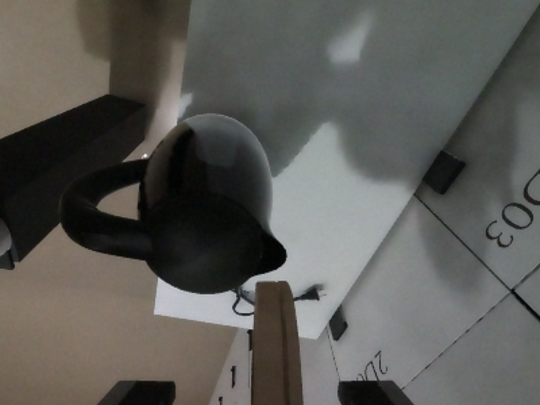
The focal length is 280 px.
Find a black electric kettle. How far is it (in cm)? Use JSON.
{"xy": [215, 195], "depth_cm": 23.2}
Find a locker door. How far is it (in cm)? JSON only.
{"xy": [386, 334], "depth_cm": 48.2}
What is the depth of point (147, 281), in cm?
162.2
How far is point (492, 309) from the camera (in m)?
0.33
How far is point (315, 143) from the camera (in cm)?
42.6
